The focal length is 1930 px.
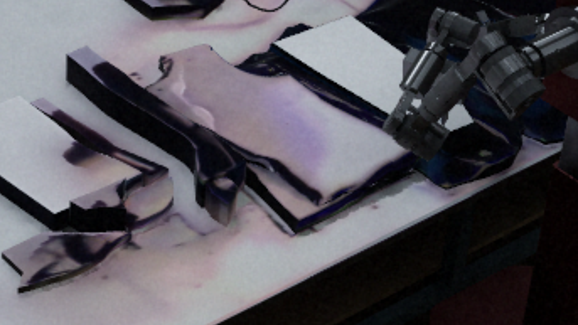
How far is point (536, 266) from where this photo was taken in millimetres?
4494

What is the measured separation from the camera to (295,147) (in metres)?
4.384

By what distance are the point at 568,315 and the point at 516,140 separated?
0.422m

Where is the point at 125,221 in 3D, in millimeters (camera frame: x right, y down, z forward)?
(-352, 127, 4140)

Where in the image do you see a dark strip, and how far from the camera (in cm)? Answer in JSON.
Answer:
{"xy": [122, 96], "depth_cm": 444.8}

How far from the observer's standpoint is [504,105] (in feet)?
12.839

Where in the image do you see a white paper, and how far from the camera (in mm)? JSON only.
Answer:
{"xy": [354, 61], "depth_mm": 4691}

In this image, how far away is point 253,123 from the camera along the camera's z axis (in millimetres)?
4441

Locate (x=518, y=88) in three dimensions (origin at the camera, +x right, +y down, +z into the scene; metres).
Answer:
(0.452, -0.146, 3.854)

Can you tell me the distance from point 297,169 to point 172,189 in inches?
11.22

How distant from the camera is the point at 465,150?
175.30 inches

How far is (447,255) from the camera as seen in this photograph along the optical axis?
4.943 meters

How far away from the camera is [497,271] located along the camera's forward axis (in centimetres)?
486.8

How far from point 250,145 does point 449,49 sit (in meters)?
0.676

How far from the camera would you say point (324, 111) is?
449.9cm

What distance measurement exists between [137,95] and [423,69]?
0.727 metres
